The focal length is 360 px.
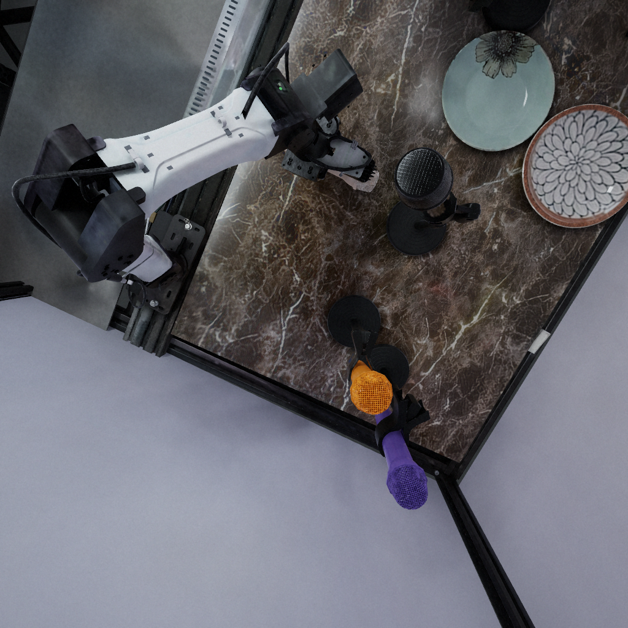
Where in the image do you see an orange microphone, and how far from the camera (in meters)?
(368,392), 0.397 meters

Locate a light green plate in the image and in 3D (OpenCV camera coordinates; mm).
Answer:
[488, 80], at (321, -430, 659)

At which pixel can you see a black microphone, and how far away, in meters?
(430, 173), 0.263 meters

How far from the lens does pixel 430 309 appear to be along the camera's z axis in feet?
2.446

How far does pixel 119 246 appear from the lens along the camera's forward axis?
337mm

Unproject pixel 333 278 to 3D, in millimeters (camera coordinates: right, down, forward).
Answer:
(41, -74, 742)

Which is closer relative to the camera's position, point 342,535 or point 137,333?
point 342,535

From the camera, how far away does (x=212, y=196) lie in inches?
28.42

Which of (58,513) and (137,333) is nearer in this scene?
(58,513)

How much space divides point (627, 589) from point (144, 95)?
106.8cm

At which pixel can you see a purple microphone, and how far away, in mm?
(401,484), 422 mm

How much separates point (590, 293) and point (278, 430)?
0.682 metres

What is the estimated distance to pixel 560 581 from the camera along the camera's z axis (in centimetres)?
51.4

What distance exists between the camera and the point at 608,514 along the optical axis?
49.3 centimetres

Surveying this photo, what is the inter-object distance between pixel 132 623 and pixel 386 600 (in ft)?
1.041

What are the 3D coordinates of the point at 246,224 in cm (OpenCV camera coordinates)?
(-13.7, -18.2, 73.0)

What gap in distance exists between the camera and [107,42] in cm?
67.7

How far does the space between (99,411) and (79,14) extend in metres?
0.725

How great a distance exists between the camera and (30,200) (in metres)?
0.335

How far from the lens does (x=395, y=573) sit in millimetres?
528

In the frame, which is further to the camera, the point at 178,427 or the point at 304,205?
the point at 304,205

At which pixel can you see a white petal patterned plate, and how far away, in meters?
(579,173), 0.681 meters
